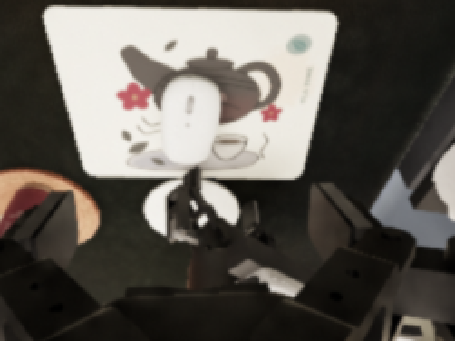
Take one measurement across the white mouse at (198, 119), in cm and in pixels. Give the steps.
Real span ~ 5.7 cm
Endpoints: (161, 119), (219, 119)
Apparent span = 219 - 161 = 58 px
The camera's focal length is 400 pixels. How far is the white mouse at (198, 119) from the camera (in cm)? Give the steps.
Distance = focal length * real span / apparent span = 400 * 5.7 / 58 = 39.3 cm
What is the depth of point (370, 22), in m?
0.364
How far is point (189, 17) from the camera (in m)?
0.357
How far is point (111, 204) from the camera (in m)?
0.531
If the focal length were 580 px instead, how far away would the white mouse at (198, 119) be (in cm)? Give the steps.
Distance = focal length * real span / apparent span = 580 * 5.7 / 58 = 57.0 cm
